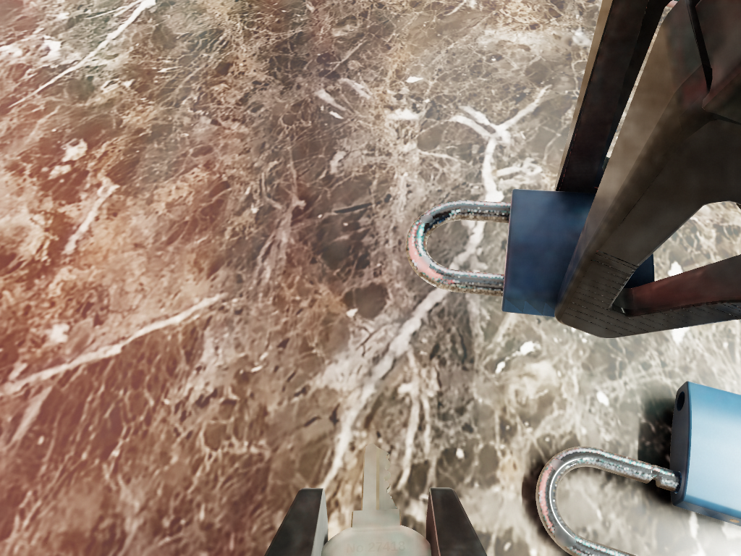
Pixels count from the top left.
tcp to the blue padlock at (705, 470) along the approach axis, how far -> The axial distance from the jaws to the blue padlock at (705, 470) is 43 mm.
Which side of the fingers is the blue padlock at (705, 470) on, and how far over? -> The lateral move that lines the hand up with the blue padlock at (705, 470) is 91 mm to the right.
